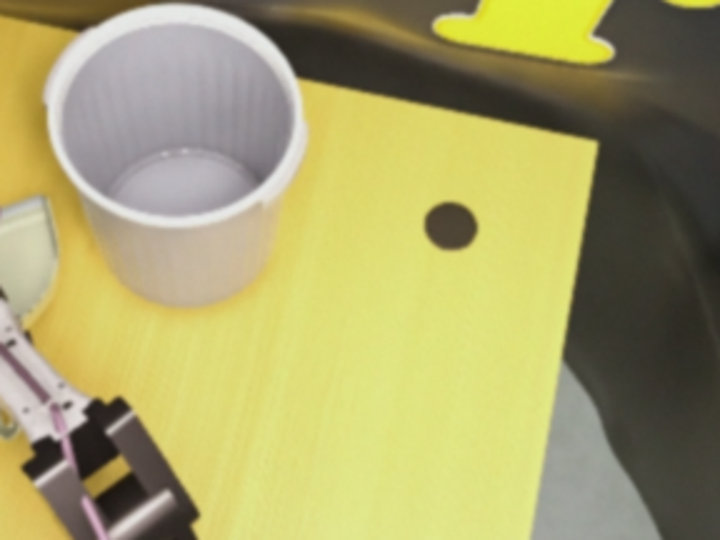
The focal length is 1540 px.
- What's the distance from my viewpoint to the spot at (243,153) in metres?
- 1.71 m
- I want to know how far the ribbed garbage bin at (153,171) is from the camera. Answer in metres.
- 1.72 m
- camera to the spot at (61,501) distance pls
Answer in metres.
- 1.13 m
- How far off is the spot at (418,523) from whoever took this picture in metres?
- 1.58 m
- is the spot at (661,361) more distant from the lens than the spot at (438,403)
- yes
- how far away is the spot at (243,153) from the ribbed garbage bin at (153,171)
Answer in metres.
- 0.10 m
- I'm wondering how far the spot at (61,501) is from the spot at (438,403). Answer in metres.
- 0.59 m
